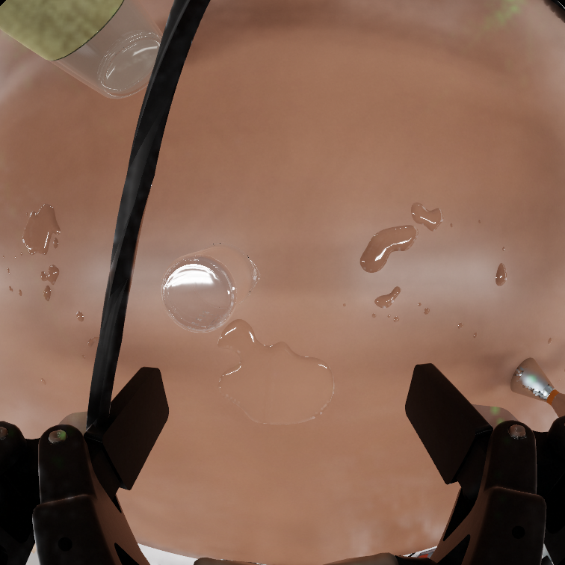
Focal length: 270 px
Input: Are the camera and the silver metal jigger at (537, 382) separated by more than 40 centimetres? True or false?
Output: false
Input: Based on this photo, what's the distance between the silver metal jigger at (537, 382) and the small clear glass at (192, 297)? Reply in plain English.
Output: They're about 32.3 centimetres apart.
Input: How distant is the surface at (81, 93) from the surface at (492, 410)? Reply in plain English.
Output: roughly 34.4 centimetres
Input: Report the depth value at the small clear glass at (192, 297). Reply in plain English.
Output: Estimated at 13.4 centimetres.
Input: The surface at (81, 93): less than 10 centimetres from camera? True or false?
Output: false
